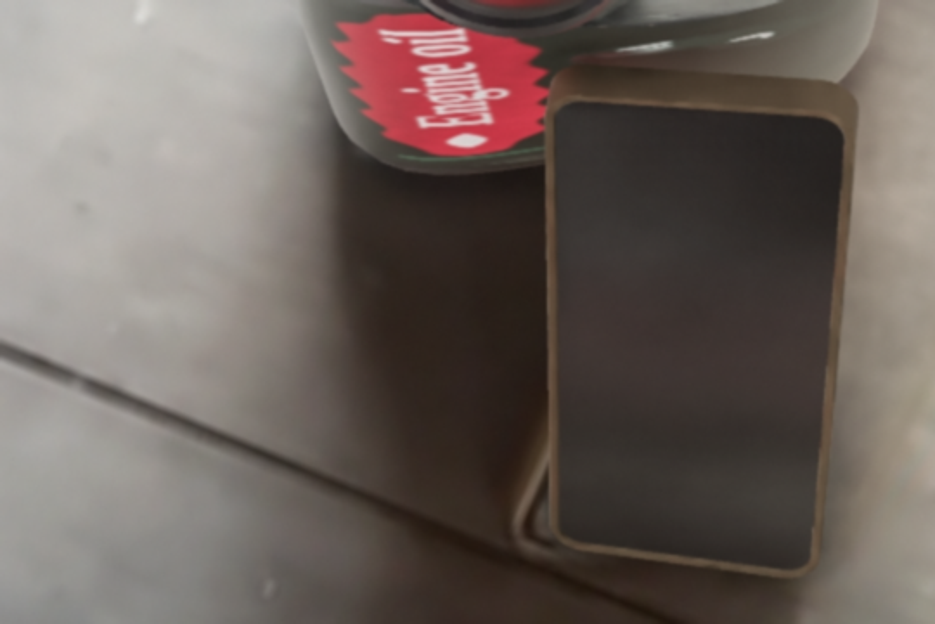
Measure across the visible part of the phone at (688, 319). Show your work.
True size: about 6.1 cm
Opposite edges: (547, 308), (841, 331)
Apparent size = sqrt((841 - 547)^2 + (331 - 308)^2) = 295 px
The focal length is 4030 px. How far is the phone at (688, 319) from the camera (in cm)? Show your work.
Distance = focal length * true size / apparent size = 4030 * 6.1 / 295 = 83.3 cm
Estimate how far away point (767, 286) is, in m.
0.816
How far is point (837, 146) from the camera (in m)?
0.783
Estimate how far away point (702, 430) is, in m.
0.853
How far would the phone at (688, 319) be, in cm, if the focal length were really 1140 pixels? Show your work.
Distance = focal length * true size / apparent size = 1140 * 6.1 / 295 = 23.6 cm
